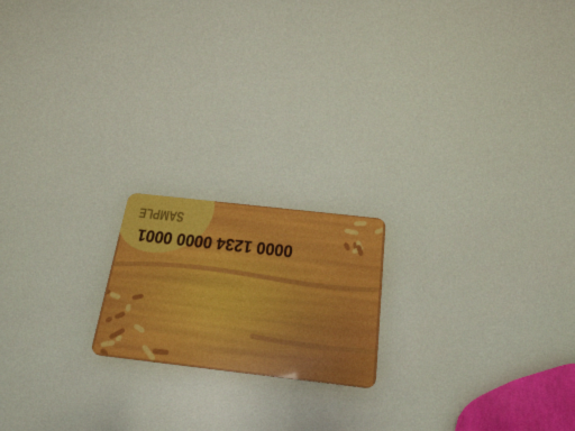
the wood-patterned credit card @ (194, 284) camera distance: 18.3 centimetres.
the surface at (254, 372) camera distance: 17.3 centimetres.
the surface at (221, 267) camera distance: 18.5 centimetres.
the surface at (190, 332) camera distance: 17.7 centimetres.
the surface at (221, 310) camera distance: 18.0 centimetres.
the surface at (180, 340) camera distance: 17.6 centimetres.
